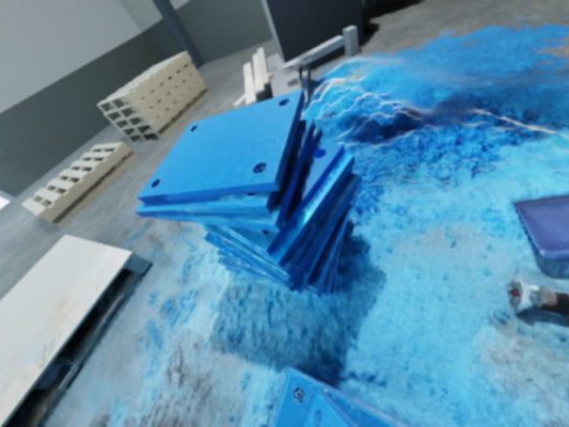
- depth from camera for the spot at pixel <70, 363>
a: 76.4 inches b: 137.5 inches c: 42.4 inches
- c
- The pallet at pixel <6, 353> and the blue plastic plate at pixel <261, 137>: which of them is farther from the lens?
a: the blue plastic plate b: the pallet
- b
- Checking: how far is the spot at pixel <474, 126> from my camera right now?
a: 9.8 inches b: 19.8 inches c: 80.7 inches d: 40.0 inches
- d
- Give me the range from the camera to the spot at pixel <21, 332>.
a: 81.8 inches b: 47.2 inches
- b
